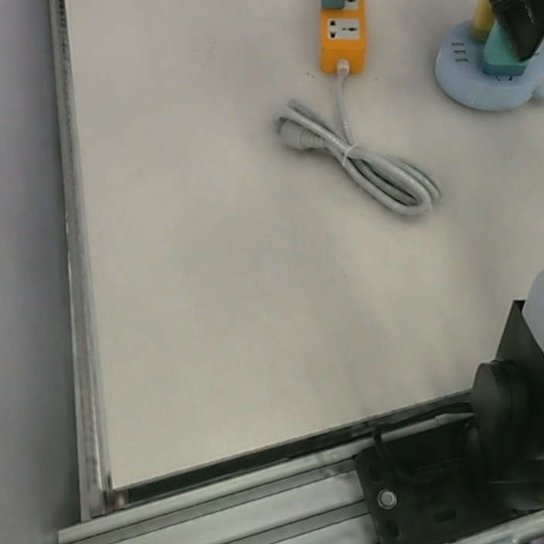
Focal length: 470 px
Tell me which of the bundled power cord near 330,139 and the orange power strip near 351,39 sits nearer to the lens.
The bundled power cord.
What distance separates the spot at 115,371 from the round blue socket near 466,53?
Around 458 mm.
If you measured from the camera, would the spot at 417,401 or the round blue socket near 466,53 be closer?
The spot at 417,401.
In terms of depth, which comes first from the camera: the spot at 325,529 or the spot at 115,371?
The spot at 325,529.
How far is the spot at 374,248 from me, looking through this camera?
Around 415 mm.
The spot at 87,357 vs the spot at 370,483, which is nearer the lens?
The spot at 370,483.
